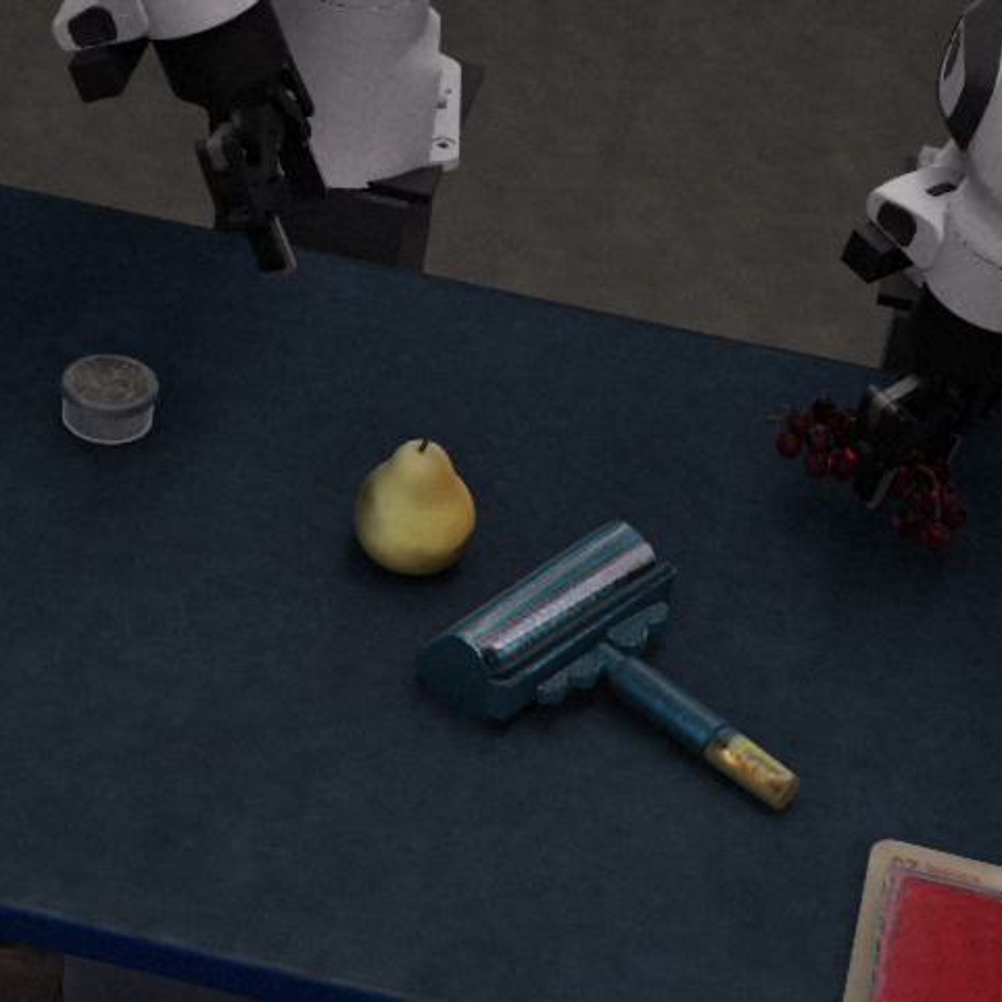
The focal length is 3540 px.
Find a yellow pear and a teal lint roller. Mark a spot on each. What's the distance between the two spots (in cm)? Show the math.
Yellow pear: pixel (433, 520), depth ≈ 217.2 cm
Teal lint roller: pixel (625, 600), depth ≈ 215.2 cm
Difference across the image ≈ 12.6 cm
Depth difference = 217.2 - 215.2 = 2.0 cm
Total distance = sqrt(difference across the image^2 + depth difference^2) = sqrt(12.6^2 + 2.0^2) = 12.8 cm
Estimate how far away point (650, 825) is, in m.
2.050
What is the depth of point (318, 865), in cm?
199.0
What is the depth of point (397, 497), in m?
2.172
